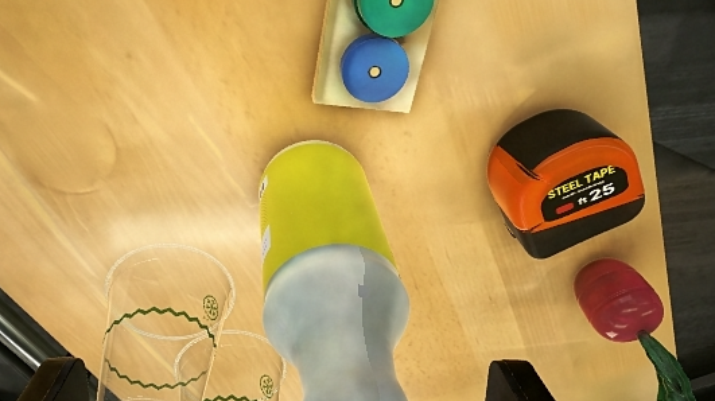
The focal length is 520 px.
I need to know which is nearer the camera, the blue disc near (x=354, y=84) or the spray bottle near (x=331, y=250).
the spray bottle
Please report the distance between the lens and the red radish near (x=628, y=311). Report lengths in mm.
about 386 mm
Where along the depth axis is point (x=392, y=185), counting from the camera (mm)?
about 354 mm
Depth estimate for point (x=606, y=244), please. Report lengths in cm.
about 41.7 cm
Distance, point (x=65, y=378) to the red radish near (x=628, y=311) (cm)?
about 38.2 cm
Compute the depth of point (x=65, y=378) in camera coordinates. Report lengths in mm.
about 92 mm
